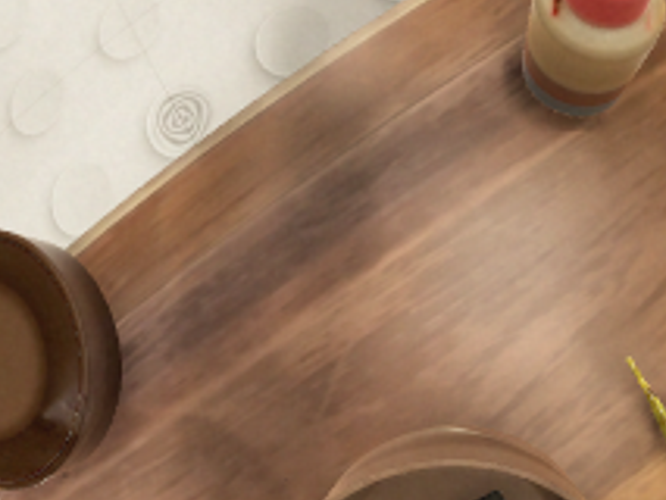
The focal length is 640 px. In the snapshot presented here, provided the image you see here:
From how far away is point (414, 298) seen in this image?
0.216m

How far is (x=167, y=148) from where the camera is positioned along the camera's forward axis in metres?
0.748

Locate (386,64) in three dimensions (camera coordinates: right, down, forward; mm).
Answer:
(18, -68, 226)

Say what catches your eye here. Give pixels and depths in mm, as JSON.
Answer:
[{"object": "glue bottle", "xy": [567, 48], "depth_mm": 159}]

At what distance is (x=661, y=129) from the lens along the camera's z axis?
0.673 feet

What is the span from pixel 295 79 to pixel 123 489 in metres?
0.170

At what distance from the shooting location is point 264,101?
0.766ft

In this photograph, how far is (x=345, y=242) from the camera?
22.3 cm

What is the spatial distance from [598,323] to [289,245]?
0.112 m

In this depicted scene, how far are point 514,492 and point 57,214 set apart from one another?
0.716m

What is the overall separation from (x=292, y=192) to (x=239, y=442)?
9.2cm

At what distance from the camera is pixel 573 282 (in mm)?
207

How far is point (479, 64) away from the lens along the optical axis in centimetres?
22.0

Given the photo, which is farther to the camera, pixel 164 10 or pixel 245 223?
pixel 164 10

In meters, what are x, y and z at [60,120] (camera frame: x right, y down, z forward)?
(-0.365, -0.165, 0.783)

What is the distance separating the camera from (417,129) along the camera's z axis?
222 mm

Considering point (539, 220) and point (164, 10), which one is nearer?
point (539, 220)
